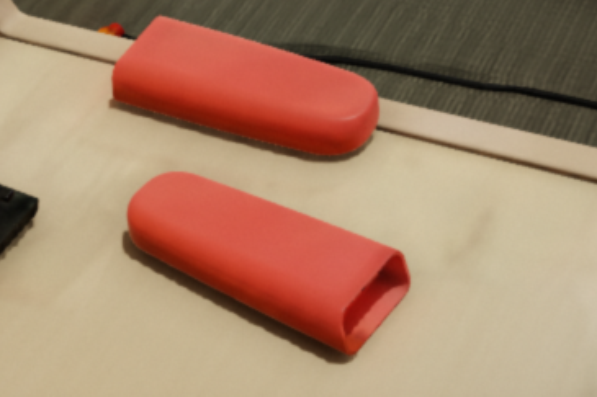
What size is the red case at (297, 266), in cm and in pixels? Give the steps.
True size ≈ 10.9 cm
Edge pixels: (139, 189), (392, 312)
Size in the image = √((392 - 139)² + (312 - 189)²) = 281 px
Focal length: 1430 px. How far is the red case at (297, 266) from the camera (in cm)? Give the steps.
Distance = focal length · true size / size in the image = 1430 · 10.9 / 281 = 55.5 cm
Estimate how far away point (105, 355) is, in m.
0.512
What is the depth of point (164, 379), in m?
0.500
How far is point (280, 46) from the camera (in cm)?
185.1
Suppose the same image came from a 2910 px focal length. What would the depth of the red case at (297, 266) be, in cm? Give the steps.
Distance = focal length · true size / size in the image = 2910 · 10.9 / 281 = 112.9 cm
